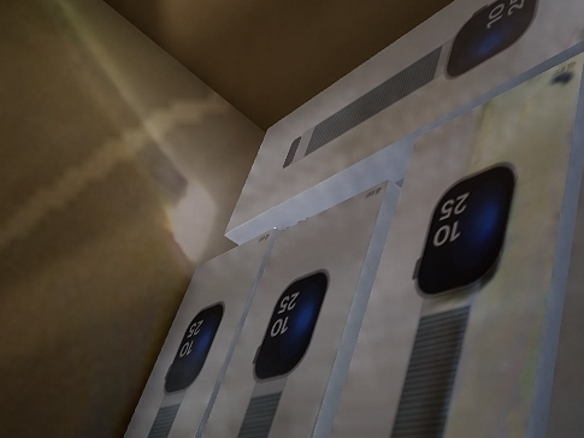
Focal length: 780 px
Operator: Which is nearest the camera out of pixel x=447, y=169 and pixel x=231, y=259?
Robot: pixel x=447, y=169
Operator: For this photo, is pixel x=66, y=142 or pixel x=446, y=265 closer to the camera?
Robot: pixel x=446, y=265
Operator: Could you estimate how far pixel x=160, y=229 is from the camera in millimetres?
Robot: 410
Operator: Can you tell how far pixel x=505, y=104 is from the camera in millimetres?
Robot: 255
